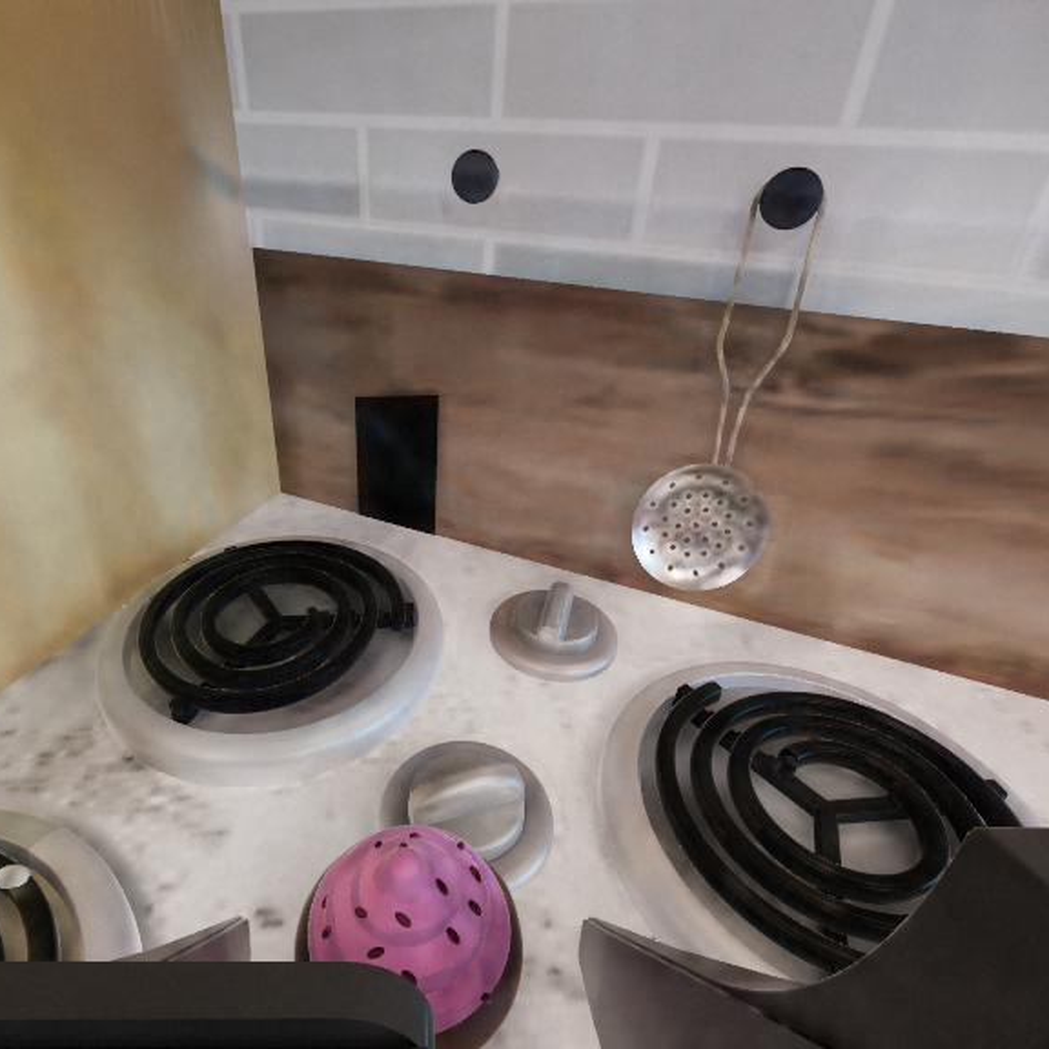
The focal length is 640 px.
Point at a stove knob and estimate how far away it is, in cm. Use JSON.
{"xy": [547, 621], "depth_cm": 25.6}
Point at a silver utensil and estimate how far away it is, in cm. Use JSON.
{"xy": [731, 556], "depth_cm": 26.7}
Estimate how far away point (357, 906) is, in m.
0.133
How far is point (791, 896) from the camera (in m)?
0.167
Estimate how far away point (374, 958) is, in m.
0.127
